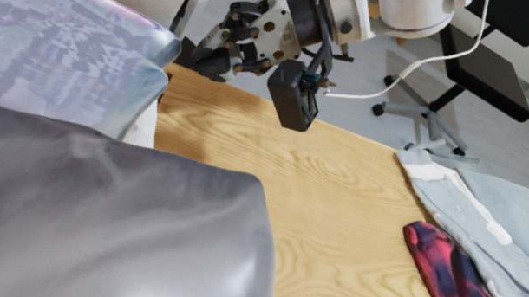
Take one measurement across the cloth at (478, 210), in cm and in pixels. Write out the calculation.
Real size ≈ 17.9 cm
Edges: (441, 165), (507, 244)
Size in pixels = √((507 − 441)² + (244 − 165)²) = 103 px
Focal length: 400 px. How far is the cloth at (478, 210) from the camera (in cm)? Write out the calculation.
Distance = focal length × real size / size in pixels = 400 × 17.9 / 103 = 69.5 cm
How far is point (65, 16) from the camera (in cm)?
42.5
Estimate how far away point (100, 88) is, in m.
0.391
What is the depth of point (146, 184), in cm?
23.8
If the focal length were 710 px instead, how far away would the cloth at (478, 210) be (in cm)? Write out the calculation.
Distance = focal length × real size / size in pixels = 710 × 17.9 / 103 = 123.4 cm
